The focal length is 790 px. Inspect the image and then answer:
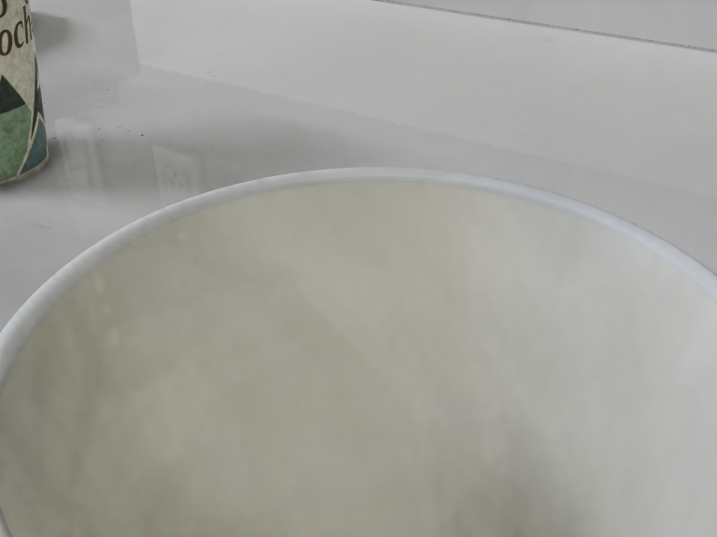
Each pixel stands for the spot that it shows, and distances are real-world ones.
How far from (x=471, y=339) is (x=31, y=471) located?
0.072 m

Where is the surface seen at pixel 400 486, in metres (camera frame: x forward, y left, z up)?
(0.152, -0.008, -0.042)

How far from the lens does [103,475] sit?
107 mm

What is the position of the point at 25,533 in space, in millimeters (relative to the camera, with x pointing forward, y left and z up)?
(78, 33, -26)

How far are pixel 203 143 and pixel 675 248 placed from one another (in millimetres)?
337

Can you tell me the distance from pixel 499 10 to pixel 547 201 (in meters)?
0.515

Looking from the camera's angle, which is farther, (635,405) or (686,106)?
(686,106)

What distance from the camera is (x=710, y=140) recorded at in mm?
408

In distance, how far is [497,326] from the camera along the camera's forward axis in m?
0.129

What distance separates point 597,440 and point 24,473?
81mm

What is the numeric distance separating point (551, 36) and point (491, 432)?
1.555 ft

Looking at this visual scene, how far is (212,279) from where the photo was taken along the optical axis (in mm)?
121

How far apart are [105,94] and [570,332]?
1.349 ft

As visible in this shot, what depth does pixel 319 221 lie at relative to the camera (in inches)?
4.96

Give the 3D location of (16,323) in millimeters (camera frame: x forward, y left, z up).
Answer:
(91, 39, -6)

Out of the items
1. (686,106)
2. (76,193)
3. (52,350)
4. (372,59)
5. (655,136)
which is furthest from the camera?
(372,59)

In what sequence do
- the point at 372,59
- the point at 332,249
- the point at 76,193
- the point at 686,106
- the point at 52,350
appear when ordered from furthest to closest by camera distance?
the point at 372,59 → the point at 686,106 → the point at 76,193 → the point at 332,249 → the point at 52,350

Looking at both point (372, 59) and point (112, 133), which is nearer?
point (112, 133)

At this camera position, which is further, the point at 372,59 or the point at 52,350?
the point at 372,59

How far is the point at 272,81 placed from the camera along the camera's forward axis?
487 mm

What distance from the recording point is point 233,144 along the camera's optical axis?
410 millimetres

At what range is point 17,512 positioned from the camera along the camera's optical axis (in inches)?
3.06

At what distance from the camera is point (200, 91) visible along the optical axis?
18.64 inches
